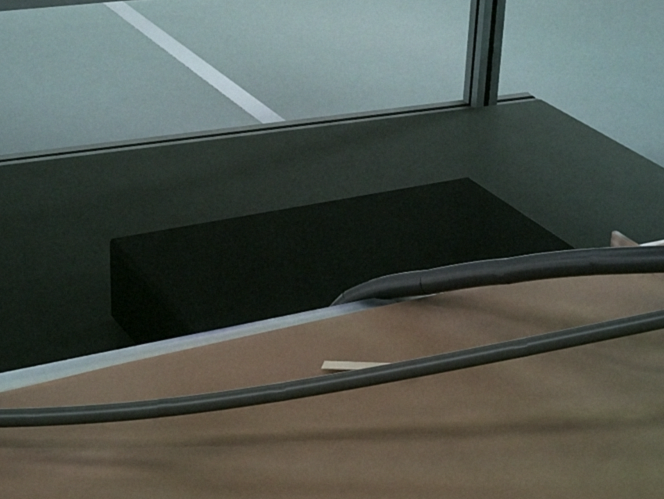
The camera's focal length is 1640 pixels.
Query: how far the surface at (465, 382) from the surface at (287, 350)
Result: about 64 mm
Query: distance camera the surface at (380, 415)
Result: about 540 mm
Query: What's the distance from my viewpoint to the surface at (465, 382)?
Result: about 562 mm
